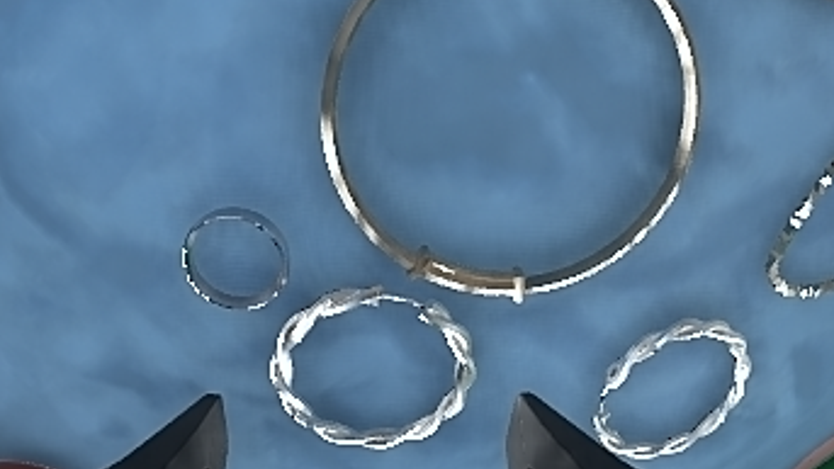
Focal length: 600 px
The plain silver ring at x=207, y=295 lies roughly 4 centimetres from the fingertips.
The twisted silver hoop at x=283, y=385 lies roughly 2 centimetres from the fingertips.
The surface at x=589, y=258 lies roughly 5 centimetres from the fingertips.
